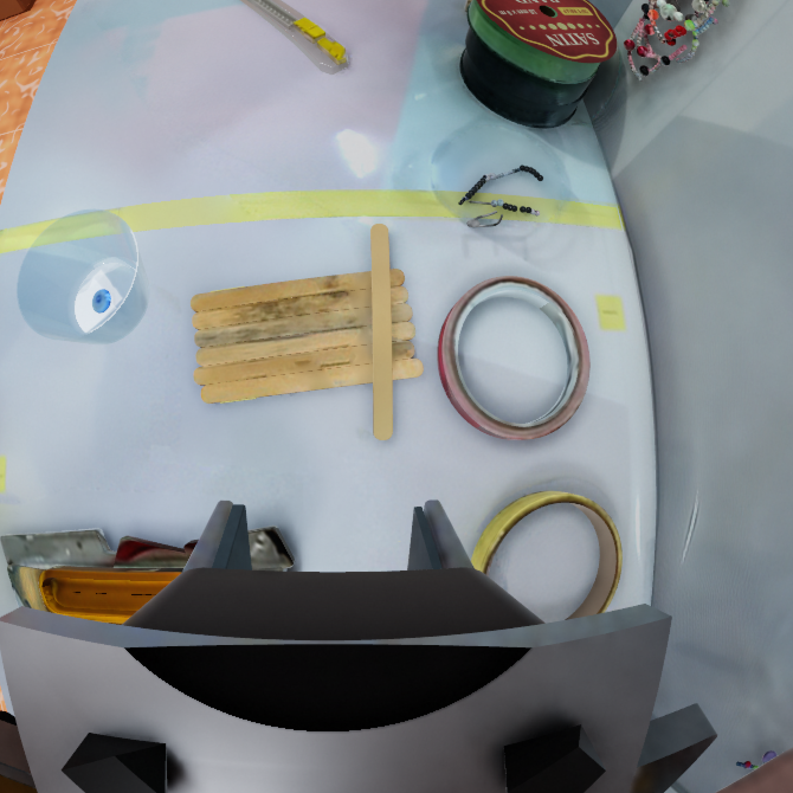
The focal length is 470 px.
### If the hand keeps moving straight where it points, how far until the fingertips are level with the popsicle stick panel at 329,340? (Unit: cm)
13.4 cm or so.

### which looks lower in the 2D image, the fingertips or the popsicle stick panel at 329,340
The fingertips are lower in the 2D image.

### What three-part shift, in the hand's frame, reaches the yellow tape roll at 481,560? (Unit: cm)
Roughly 7.4 cm to the right, 7.2 cm down and 7.8 cm forward.

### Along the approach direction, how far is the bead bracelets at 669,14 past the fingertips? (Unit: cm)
8.2 cm along the approach axis.

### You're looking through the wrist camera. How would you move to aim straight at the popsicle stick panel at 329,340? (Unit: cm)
0.1 cm to the right and 2.3 cm up, then it's aligned.

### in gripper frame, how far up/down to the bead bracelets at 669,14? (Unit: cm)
For the arm to point straight at the bead bracelets at 669,14, its up/down shift in the end effector's frame is 20.2 cm up.

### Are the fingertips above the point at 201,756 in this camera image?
Yes.

